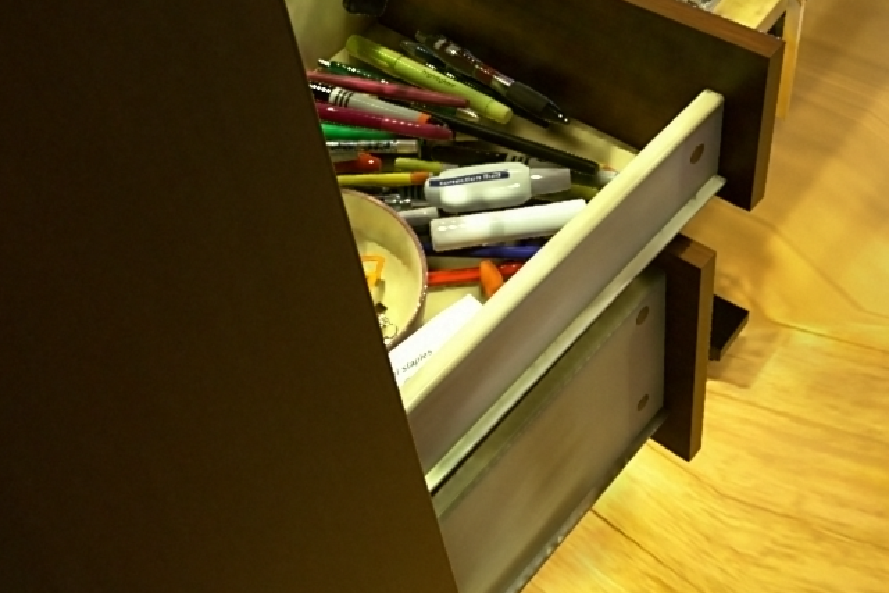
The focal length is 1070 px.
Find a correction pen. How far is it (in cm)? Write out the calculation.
Position in the image: (502, 182)
Edges: (425, 194), (530, 181)
Span in the image = √((530 - 425)² + (194 - 181)²) = 106 px
Actual span ≈ 6.3 cm
Depth = focal length · actual span / span in the image = 1070 · 6.3 / 106 = 63.6 cm
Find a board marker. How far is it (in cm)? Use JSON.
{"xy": [514, 229], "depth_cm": 61.0}
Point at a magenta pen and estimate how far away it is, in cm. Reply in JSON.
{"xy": [350, 114], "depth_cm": 69.6}
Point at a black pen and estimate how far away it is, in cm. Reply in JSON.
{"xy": [571, 163], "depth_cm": 64.8}
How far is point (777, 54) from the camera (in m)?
0.56
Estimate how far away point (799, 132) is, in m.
1.99
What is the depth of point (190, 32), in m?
0.26
